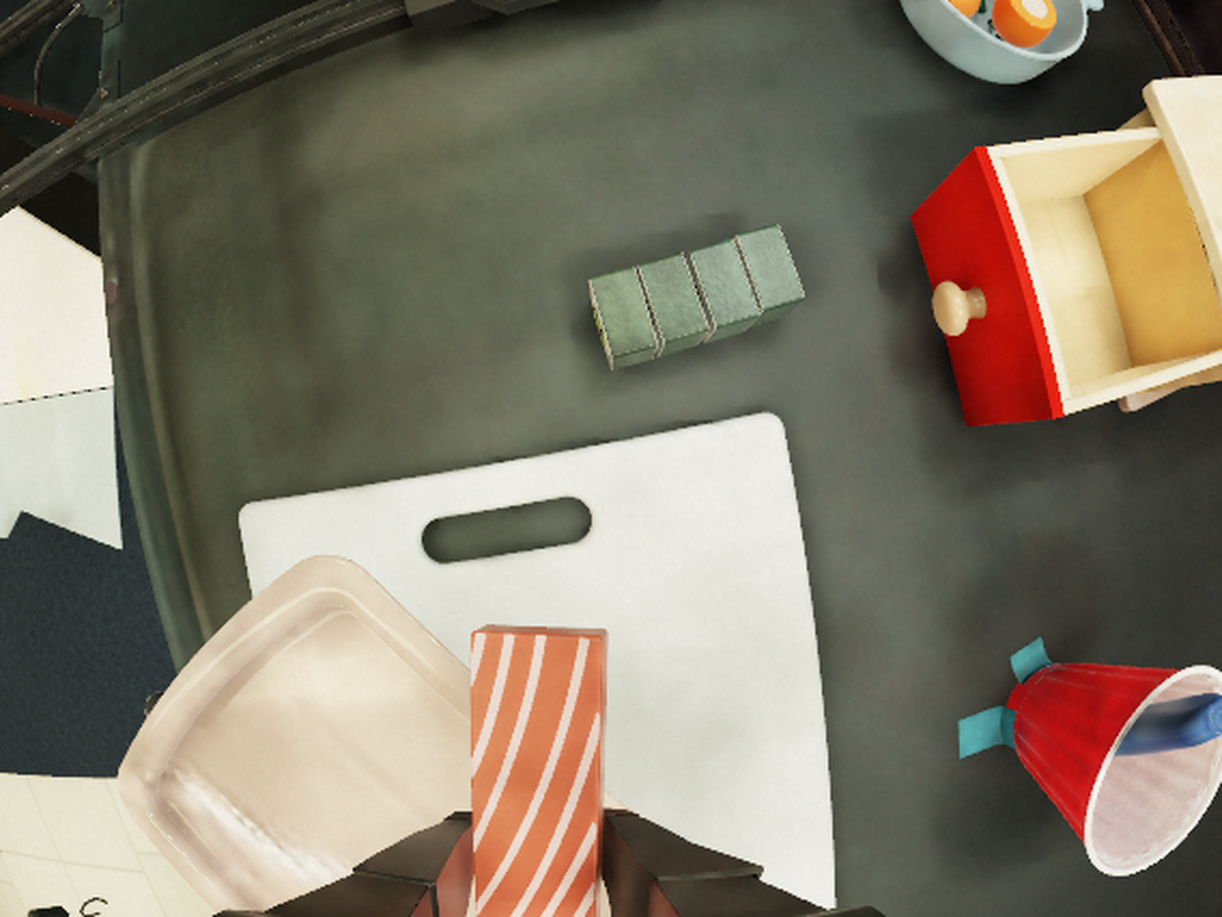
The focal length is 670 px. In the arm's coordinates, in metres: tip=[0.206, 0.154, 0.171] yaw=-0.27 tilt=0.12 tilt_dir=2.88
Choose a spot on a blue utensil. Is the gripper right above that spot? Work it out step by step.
Blue utensil: at (1199, 726)
Going straight down, the gripper lands at: (580, 632)
Offset right in the image ≈ 0.221 m
Offset up in the image ≈ -0.020 m
Image right, in the arm's axes = (cos(yaw), sin(yaw)) = (cos(-0.27), sin(-0.27)) = (0.964, -0.267)
Image up, in the arm's axes = (-sin(yaw), cos(yaw)) = (0.267, 0.964)
Move = offset right × image right + offset up × image up = 0.221 × (0.964, -0.267) + (-0.020) × (0.267, 0.964) = (0.208, -0.078) m
New position = tip + move = (0.206, 0.154) + (0.208, -0.078) = (0.414, 0.076) m
Distance to move = √(0.208² + (-0.078)²) = 0.222 m
Lined up (within 0.02 m)? 0.222 ≥ 0.02, so no
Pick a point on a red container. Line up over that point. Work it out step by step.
Red container: at (1059, 726)
Going straight down, the gripper lands at: (580, 632)
Offset right in the image ≈ 0.224 m
Offset up in the image ≈ -0.050 m
Image right, in the arm's axes = (cos(yaw), sin(yaw)) = (cos(-0.27), sin(-0.27)) = (0.964, -0.267)
Image up, in the arm's axes = (-sin(yaw), cos(yaw)) = (0.267, 0.964)
Move = offset right × image right + offset up × image up = 0.224 × (0.964, -0.267) + (-0.050) × (0.267, 0.964) = (0.203, -0.108) m
New position = tip + move = (0.206, 0.154) + (0.203, -0.108) = (0.409, 0.046) m
Distance to move = √(0.203² + (-0.108)²) = 0.230 m
Already lined up (within 0.02 m)? 0.230 ≥ 0.02, so no
